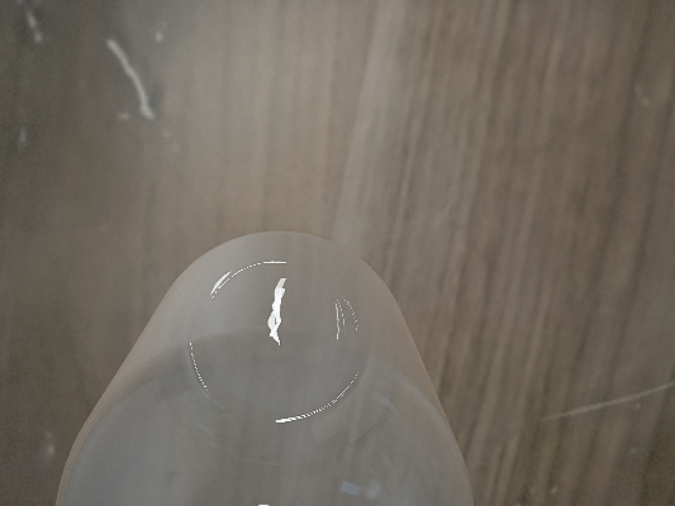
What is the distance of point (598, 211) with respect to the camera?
8.11 inches

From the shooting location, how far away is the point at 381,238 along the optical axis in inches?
8.07

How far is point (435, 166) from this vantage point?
0.662 ft

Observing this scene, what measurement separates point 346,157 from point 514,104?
0.143ft

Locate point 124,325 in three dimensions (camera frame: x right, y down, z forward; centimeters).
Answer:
(-5.5, 1.9, 20.7)

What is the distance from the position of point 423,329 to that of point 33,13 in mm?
125

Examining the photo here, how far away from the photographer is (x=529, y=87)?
0.199 metres

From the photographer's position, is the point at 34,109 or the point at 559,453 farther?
the point at 559,453

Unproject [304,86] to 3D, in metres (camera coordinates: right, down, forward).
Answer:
(-0.008, -0.041, 0.196)

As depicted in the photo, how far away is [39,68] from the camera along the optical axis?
0.192 meters

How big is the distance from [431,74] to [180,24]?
0.062 metres

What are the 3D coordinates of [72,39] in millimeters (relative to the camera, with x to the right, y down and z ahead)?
(-64, -52, 191)

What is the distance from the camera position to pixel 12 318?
0.672 feet

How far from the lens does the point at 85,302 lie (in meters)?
0.205

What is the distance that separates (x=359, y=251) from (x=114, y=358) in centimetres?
7.0

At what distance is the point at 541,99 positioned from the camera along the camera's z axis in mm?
199

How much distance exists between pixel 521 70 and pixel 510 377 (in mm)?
80

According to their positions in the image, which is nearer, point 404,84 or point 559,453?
point 404,84

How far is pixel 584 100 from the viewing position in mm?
200

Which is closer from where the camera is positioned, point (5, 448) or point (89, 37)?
point (89, 37)
